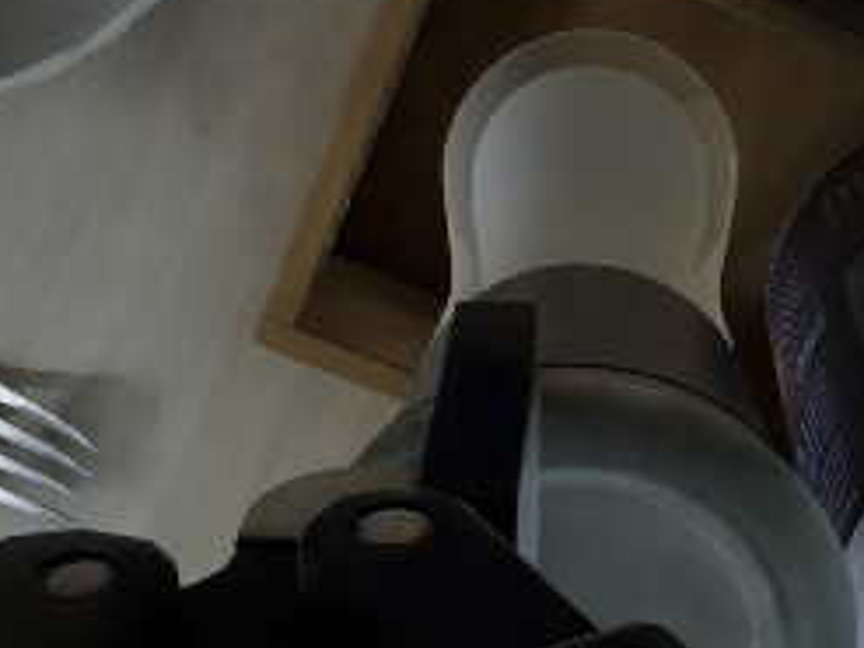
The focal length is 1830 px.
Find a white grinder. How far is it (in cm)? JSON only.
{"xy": [515, 176], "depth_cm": 30.9}
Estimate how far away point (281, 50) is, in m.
0.38
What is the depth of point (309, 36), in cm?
38.3
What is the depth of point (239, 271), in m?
0.40
